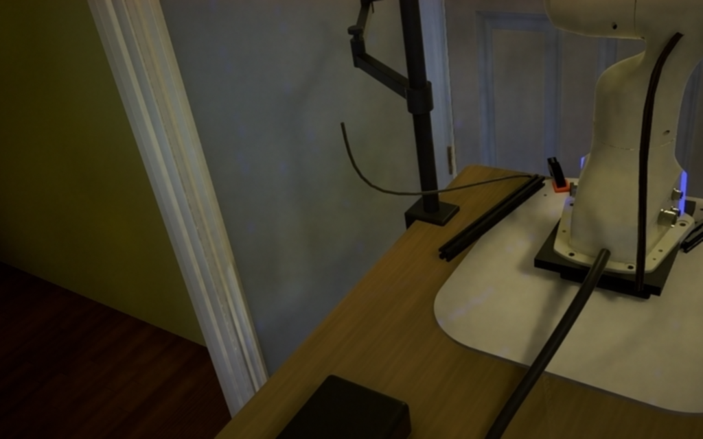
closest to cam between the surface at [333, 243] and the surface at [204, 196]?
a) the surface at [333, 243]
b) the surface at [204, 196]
b) the surface at [204, 196]
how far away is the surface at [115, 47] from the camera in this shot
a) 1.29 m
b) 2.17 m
a) 1.29 m
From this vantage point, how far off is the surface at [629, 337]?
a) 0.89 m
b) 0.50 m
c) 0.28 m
a) 0.89 m
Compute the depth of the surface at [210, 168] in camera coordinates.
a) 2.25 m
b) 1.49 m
b) 1.49 m
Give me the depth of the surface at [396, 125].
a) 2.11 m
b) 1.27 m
a) 2.11 m
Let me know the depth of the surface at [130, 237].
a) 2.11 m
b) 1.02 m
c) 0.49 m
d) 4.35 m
a) 2.11 m
